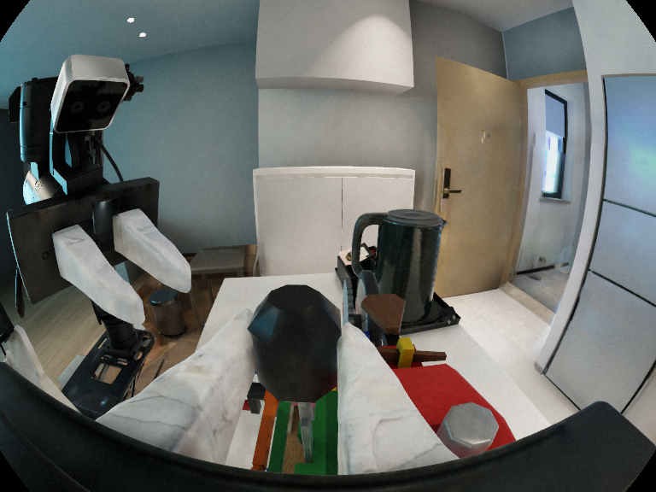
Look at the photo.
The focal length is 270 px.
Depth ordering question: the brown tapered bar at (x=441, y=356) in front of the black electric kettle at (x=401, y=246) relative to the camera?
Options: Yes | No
Yes
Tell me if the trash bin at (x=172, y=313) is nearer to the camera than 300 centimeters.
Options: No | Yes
Yes
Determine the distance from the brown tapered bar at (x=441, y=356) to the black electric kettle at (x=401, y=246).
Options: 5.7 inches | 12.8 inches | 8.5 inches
12.8 inches
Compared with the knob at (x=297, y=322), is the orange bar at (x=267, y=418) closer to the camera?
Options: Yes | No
No
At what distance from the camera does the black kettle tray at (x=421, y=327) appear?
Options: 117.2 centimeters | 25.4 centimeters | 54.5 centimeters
54.5 centimeters
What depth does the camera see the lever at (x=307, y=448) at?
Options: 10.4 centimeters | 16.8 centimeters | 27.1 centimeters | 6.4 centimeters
10.4 centimeters
